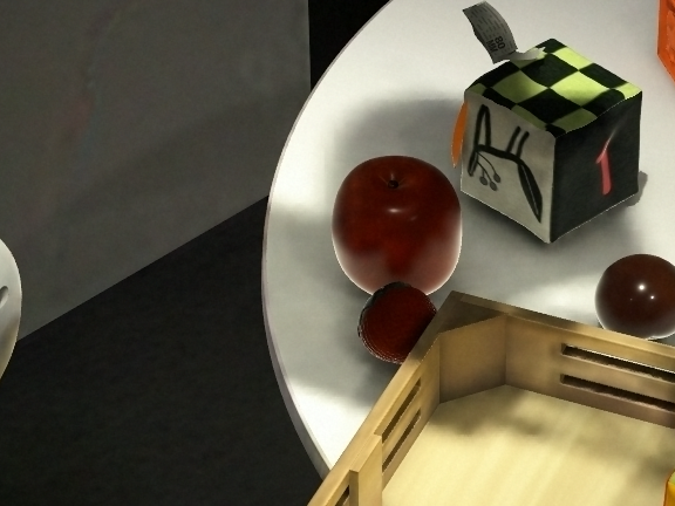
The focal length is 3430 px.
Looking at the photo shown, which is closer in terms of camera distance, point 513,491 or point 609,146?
point 513,491

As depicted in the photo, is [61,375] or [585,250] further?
[61,375]

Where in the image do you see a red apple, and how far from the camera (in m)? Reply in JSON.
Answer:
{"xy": [380, 237], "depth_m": 1.903}

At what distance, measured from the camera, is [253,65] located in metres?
3.16

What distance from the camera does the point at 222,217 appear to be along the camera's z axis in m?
3.22

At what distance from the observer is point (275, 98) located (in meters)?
3.20

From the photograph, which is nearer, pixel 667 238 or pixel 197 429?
pixel 667 238

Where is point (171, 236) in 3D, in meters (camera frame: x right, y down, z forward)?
(-0.154, -0.016, 3.180)

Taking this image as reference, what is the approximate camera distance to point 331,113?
2.10 metres

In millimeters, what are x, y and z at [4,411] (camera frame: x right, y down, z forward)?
(-294, 140, 3026)

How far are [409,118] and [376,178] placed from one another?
17.9cm

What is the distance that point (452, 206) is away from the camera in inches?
75.62

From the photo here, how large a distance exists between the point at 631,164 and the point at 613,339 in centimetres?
19.3

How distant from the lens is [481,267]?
197.6 cm

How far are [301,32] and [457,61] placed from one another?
41.37 inches

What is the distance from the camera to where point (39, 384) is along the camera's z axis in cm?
305.5

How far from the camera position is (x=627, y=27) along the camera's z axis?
7.133 ft

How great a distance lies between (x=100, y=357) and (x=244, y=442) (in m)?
0.18
